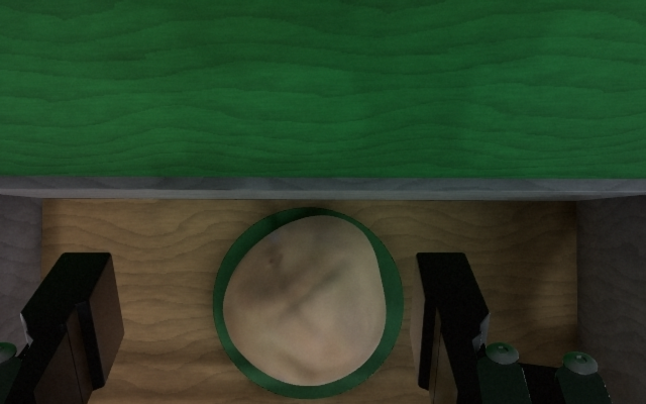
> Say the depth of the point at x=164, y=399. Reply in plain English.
Somewhere near 25.8 cm.
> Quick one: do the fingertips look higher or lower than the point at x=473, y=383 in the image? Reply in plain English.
The fingertips are higher in the image.
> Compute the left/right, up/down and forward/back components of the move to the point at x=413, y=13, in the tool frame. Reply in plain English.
Measured from the fingertips in the gripper frame, the point at x=413, y=13 lies 2.8 cm to the right, 3.9 cm up and 4.1 cm forward.
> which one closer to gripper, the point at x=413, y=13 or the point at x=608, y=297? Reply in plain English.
Looks like the point at x=413, y=13.
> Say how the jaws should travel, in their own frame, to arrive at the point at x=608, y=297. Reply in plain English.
Go 10.6 cm to the right, 6.6 cm down and 9.4 cm forward.
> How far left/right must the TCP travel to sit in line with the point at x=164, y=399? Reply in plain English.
Best guess: 5.0 cm to the left.
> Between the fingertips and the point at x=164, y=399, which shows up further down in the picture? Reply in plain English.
The point at x=164, y=399 is further down in the picture.
